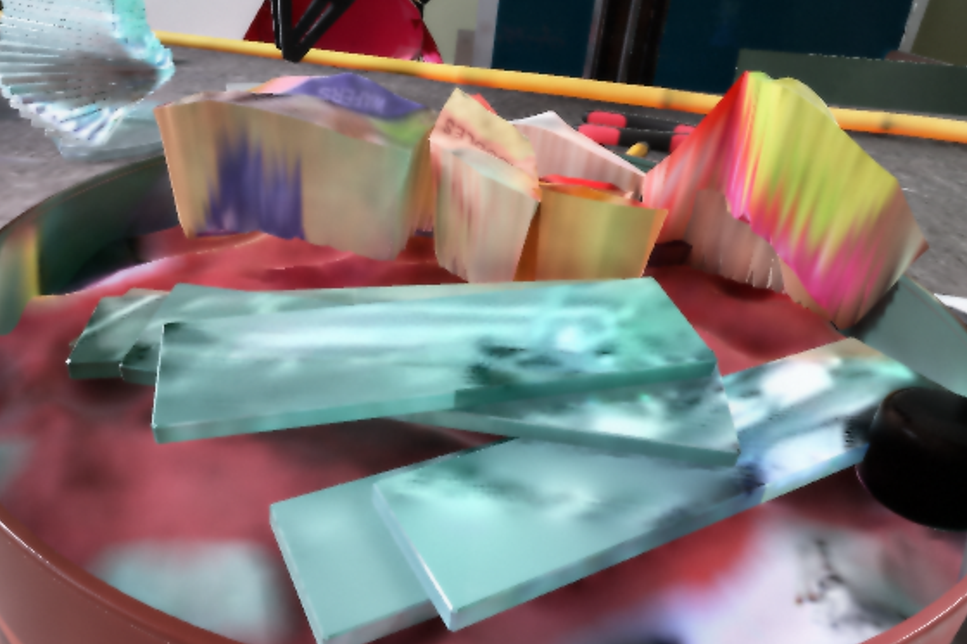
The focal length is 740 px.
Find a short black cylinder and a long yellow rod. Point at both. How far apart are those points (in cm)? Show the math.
Short black cylinder: at (940, 479), depth ≈ 13.7 cm
Long yellow rod: at (353, 63), depth ≈ 76.7 cm
Offset in the image plane ≈ 31.0 cm
Depth offset = 76.7 − 13.7 = 63.0 cm
Total distance = √(offset in the image plane² + depth offset²) = √(31.0² + 63.0²) = 70.2 cm
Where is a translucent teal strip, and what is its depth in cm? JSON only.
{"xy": [456, 546], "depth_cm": 12.0}
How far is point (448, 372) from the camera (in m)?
0.146
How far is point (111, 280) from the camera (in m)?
0.216
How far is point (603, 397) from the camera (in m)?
0.148
